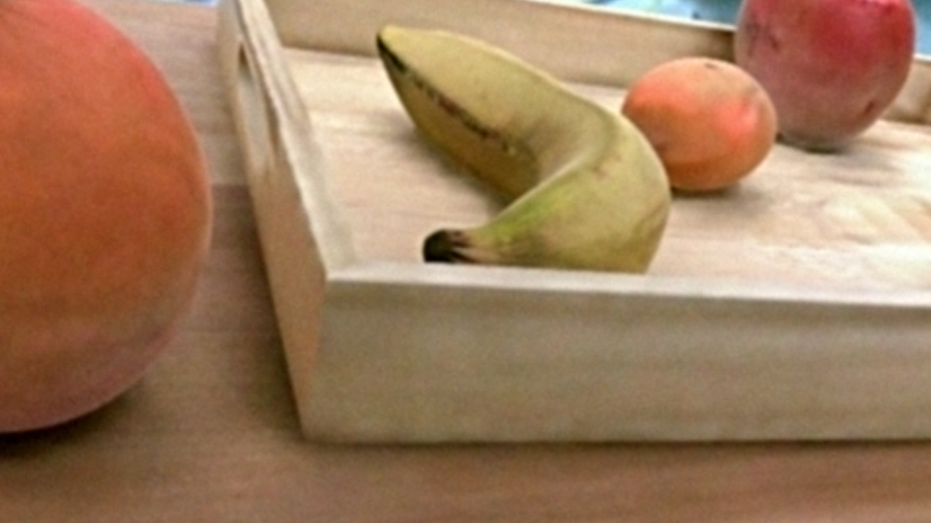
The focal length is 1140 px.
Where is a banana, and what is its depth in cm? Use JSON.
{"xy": [485, 92], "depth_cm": 35.1}
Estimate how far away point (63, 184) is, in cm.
17.1
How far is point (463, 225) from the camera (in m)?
0.326
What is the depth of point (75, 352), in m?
0.179
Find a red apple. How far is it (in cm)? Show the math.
Pixel: (850, 20)
Endpoints: (739, 8), (901, 89)
Apparent size = sqrt((901 - 739)^2 + (89 - 8)^2) = 181 px
Actual size ≈ 7.6 cm
Distance from the camera = focal length * actual size / apparent size = 1140 * 7.6 / 181 = 47.9 cm
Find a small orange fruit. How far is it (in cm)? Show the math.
Pixel: (709, 133)
Endpoints: (667, 64), (742, 177)
Apparent size = sqrt((742 - 667)^2 + (177 - 64)^2) = 136 px
Actual size ≈ 4.7 cm
Distance from the camera = focal length * actual size / apparent size = 1140 * 4.7 / 136 = 39.4 cm
